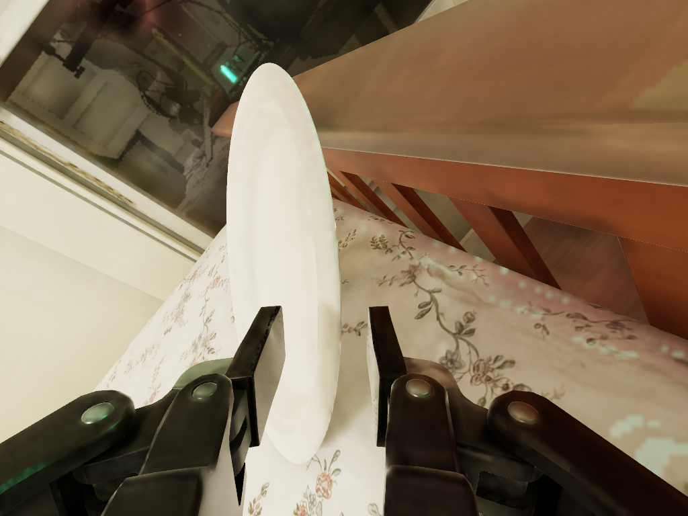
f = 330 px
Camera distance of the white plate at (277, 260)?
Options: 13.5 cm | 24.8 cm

24.8 cm

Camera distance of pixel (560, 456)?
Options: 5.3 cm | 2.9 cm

5.3 cm

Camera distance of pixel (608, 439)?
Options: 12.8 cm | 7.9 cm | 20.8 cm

12.8 cm

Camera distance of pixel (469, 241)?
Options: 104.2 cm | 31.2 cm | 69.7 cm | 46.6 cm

104.2 cm

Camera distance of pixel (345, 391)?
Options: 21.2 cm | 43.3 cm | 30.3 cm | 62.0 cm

21.2 cm

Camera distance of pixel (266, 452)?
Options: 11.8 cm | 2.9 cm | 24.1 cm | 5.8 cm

24.1 cm

